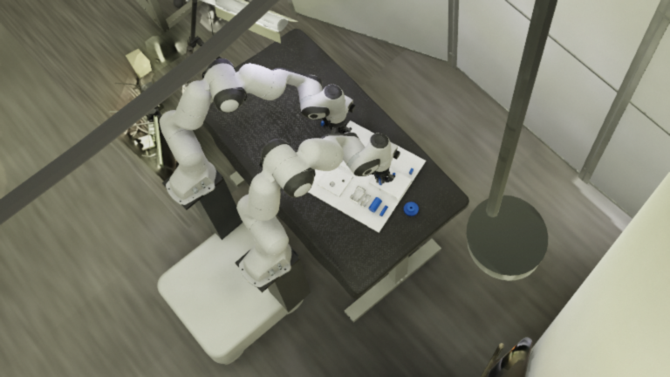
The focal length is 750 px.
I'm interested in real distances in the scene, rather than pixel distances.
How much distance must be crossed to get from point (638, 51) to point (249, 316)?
2.019m

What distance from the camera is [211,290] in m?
3.578

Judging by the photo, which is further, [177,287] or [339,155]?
[177,287]

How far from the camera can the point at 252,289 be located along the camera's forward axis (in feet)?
11.702

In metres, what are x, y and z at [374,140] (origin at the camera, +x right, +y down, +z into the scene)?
(0.146, -0.175, 2.772)

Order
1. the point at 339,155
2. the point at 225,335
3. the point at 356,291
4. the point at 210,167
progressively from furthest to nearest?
the point at 225,335 → the point at 210,167 → the point at 356,291 → the point at 339,155

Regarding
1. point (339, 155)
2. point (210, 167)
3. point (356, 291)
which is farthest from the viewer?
point (210, 167)

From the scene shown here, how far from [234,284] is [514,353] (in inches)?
52.19

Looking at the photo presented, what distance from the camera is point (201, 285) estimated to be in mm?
3590

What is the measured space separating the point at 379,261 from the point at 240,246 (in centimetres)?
89.6

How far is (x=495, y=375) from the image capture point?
3228 millimetres

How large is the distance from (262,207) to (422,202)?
0.838 metres

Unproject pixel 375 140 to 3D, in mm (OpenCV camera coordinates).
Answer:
(150, -175, 2772)

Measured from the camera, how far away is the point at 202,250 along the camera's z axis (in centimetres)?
366.6

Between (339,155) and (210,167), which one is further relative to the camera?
(210,167)

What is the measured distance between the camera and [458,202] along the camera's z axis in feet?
10.240

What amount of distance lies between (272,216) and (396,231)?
65.5cm

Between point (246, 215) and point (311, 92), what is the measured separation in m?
0.582

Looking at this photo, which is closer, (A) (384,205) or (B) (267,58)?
(A) (384,205)

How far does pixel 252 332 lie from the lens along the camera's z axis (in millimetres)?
3496

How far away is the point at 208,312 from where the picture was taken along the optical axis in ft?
11.589

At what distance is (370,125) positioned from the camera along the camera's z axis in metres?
3.303

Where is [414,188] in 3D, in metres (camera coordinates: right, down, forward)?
(0.336, -0.002, 3.163)
